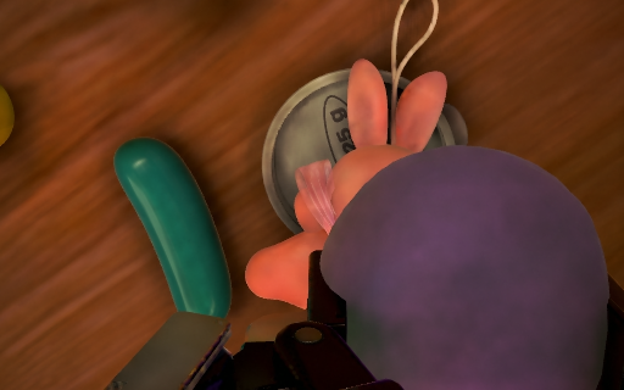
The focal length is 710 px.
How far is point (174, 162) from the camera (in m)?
0.231
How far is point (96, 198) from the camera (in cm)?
25.3
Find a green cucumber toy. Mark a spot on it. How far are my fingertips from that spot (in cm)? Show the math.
Where the fingertips would meet: pixel (445, 283), depth ≈ 16.9 cm
Green cucumber toy: pixel (190, 222), depth ≈ 23.4 cm
Ahead = object depth - fingertip depth = 23.4 - 16.9 = 6.5 cm
Right of the fingertips ≈ -7.2 cm
Down from the fingertips ≈ -1.2 cm
Distance = √(ahead² + right² + down²) = √(6.5² + (-7.2)² + (-1.2)²) = 9.8 cm
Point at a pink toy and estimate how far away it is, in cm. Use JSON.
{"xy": [322, 200], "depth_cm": 21.8}
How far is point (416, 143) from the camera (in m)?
0.226
